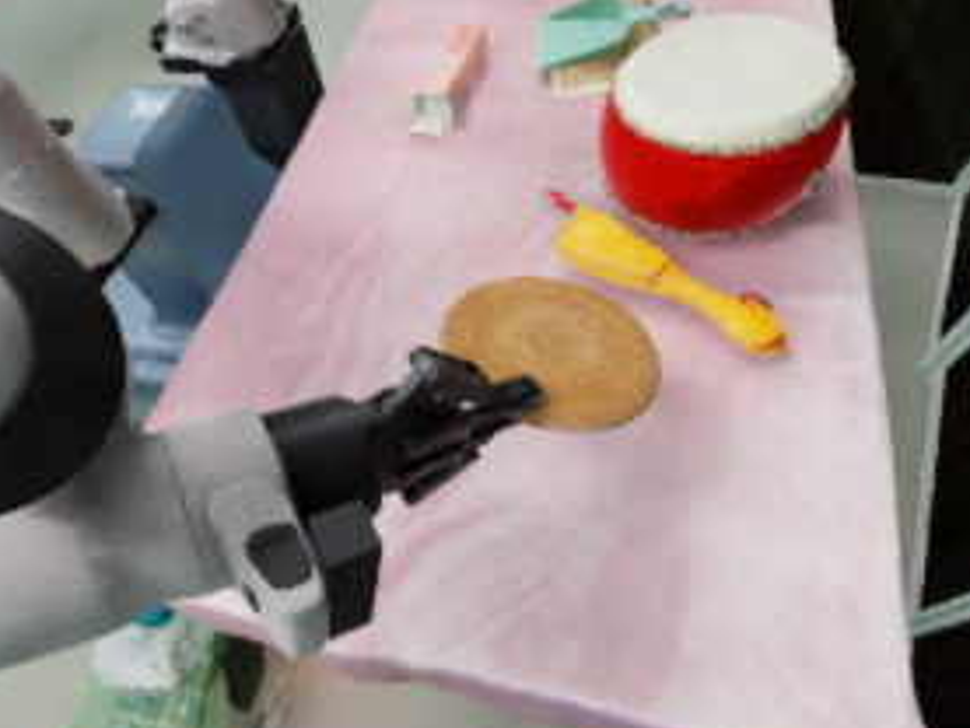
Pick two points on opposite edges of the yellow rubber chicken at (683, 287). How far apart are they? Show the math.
Real size: about 23.9 cm
Edges: (563, 227), (787, 339)
Size in pixels = sqrt((787 - 563)^2 + (339 - 227)^2) = 250 px
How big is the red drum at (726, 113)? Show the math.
Real size: about 23.0 cm
Edges: (726, 14), (726, 238)
Size in pixels = 238 - 14 = 224 px
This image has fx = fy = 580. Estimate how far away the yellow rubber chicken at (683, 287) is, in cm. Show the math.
Depth = focal length * real size / size in pixels = 580 * 23.9 / 250 = 55.4 cm
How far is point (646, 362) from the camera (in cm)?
40.5
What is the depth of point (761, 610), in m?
0.44
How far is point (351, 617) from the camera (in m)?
0.30
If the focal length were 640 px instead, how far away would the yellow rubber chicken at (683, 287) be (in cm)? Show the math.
Depth = focal length * real size / size in pixels = 640 * 23.9 / 250 = 61.2 cm
